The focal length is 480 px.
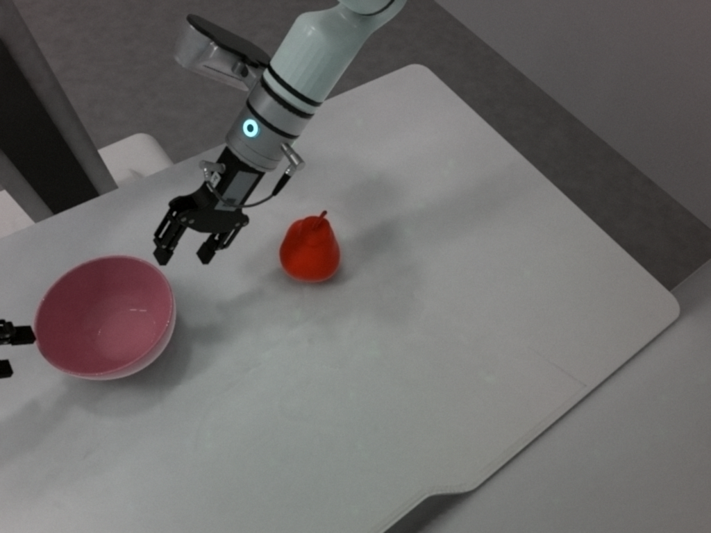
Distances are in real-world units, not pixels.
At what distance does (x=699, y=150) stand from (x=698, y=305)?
1242mm

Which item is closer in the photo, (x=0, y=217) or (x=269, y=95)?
(x=269, y=95)

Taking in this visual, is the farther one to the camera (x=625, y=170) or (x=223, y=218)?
(x=625, y=170)

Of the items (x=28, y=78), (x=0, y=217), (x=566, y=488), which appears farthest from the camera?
(x=0, y=217)

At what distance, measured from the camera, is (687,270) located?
160.4 centimetres

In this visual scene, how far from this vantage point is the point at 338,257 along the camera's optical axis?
62.7 centimetres

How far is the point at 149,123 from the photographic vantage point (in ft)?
5.790

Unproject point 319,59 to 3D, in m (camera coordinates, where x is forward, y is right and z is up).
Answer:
(0.400, -0.030, 0.172)

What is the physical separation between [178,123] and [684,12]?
169.2 cm

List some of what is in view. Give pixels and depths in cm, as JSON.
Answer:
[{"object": "pink bowl", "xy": [130, 293], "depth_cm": 60.2}, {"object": "red fruit", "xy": [307, 263], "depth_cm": 59.2}]

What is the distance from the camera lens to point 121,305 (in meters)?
0.603

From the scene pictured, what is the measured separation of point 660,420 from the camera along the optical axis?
0.275 meters

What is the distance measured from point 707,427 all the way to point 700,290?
0.760 m

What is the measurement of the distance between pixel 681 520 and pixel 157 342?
1.575 ft

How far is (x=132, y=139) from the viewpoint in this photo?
1.307 metres

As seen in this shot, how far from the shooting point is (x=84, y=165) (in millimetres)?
909

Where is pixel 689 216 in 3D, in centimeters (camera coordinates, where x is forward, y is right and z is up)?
(171.8, 119.2, 17.7)

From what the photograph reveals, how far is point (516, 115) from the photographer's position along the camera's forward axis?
191.6 cm
